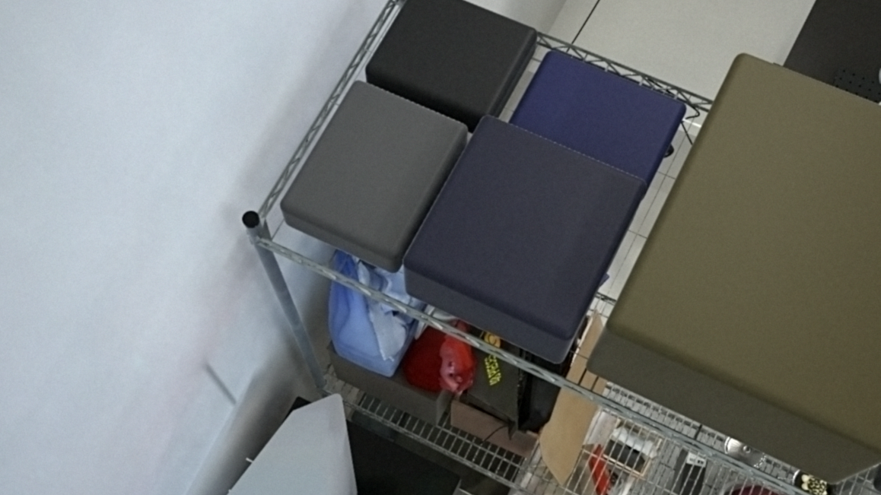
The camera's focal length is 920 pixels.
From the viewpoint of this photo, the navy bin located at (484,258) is 4 feet away.
